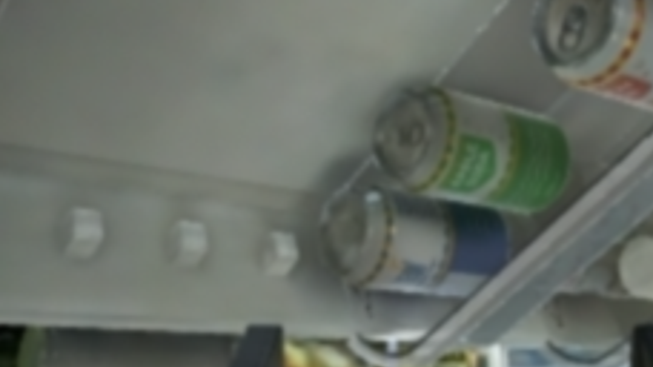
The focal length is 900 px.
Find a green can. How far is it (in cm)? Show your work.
Pixel: (476, 159)
Opposite edges: (375, 125), (566, 178)
Size in pixels = √((566 - 375)² + (178 - 125)²) = 198 px
Actual size ≈ 12.7 cm
Distance = focal length × actual size / size in pixels = 900 × 12.7 / 198 = 57.7 cm
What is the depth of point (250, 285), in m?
0.556
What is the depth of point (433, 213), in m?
0.576
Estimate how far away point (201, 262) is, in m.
0.543
